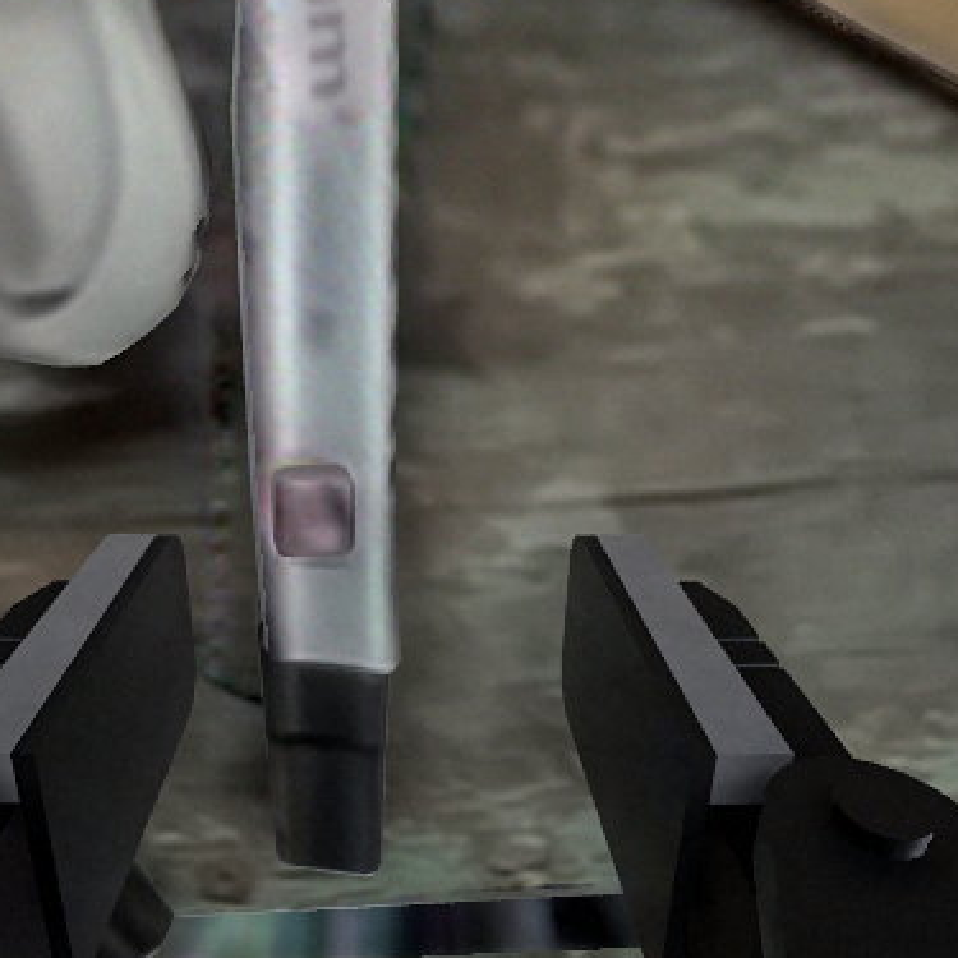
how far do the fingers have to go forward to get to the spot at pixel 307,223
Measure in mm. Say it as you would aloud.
Seven millimetres
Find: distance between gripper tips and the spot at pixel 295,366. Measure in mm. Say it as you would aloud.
Twenty-nine millimetres
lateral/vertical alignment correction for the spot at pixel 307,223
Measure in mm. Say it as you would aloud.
Six millimetres left, forty-one millimetres up
